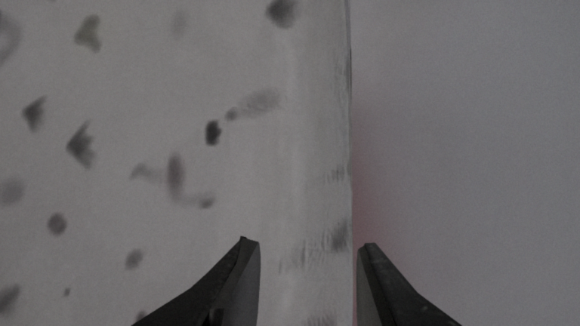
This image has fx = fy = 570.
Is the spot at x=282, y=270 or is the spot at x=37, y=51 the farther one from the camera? the spot at x=37, y=51
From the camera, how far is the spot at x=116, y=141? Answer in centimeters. 28.0cm
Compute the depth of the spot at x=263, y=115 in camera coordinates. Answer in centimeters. 26.5cm
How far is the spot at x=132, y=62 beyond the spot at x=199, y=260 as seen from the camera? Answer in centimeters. 4.2cm
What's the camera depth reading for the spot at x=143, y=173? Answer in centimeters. 27.2cm
